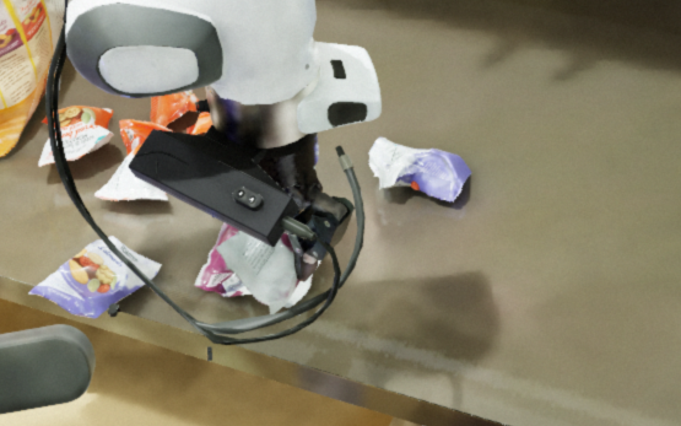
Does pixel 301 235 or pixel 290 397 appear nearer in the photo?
pixel 301 235

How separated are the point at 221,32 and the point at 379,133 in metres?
0.482

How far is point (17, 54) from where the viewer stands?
5.168ft

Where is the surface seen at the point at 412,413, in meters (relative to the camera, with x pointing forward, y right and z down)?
(1.362, 0.063, 0.173)

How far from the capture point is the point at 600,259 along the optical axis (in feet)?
4.658

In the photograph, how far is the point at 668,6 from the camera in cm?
164.0

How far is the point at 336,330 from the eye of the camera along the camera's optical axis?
1.405 metres

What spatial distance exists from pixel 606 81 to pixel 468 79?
14.0cm

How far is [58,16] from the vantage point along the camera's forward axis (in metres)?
1.634

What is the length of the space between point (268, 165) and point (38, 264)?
1.277 feet

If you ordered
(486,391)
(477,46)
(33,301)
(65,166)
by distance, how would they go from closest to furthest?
(65,166) < (486,391) < (33,301) < (477,46)

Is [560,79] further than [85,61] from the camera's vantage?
Yes

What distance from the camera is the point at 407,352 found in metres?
1.377

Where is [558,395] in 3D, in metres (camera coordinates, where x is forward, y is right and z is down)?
(1.325, 0.184, 0.154)

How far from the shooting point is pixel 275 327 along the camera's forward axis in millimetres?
1418

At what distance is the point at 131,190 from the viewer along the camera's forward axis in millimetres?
1530

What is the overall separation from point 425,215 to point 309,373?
201mm
